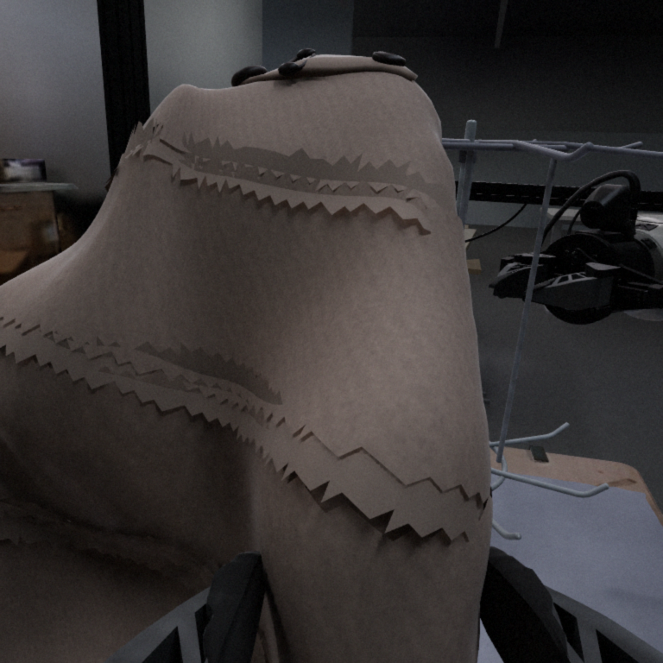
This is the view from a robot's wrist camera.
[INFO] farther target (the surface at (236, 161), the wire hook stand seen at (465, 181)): The wire hook stand seen at (465, 181).
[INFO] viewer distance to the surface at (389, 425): 9.2 cm.
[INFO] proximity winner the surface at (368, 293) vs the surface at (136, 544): The surface at (368, 293).
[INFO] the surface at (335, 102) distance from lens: 16.2 cm.
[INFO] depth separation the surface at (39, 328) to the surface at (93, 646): 3.1 cm.
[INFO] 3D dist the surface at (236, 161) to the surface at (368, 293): 6.2 cm.
